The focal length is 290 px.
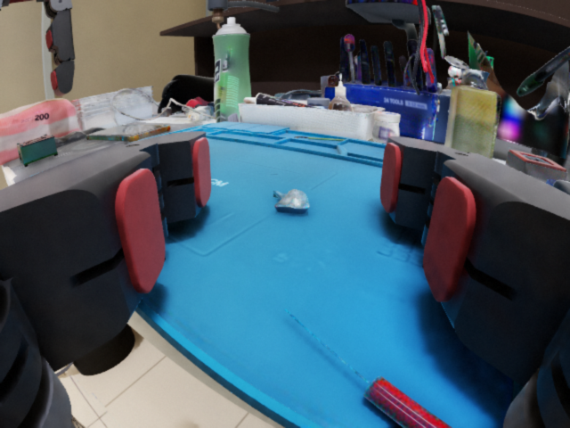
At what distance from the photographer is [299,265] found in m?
0.123

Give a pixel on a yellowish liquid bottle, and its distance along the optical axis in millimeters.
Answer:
(465, 117), 275 millimeters

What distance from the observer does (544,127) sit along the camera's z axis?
26.8cm

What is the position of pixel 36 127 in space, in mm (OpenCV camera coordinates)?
(-482, -167, 401)

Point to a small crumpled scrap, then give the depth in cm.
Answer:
[289,203], 16.4 cm

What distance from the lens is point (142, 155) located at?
0.083 m

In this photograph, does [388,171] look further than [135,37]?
No

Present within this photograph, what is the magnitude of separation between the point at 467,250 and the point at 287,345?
0.196 feet

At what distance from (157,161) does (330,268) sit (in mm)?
85

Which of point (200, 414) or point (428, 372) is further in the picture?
point (200, 414)

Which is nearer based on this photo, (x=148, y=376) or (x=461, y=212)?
(x=461, y=212)

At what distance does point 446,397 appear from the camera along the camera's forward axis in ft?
0.205

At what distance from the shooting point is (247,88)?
46.6 centimetres

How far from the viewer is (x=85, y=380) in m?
0.796

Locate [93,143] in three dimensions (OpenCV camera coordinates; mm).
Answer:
(-325, -120, 407)

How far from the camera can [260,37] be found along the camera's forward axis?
41.55 inches

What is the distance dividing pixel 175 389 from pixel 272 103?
96.1cm

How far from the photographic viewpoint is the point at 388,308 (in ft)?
0.321

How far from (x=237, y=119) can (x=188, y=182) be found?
37.6 cm

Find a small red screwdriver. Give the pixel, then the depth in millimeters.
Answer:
(398, 407), 57 millimeters
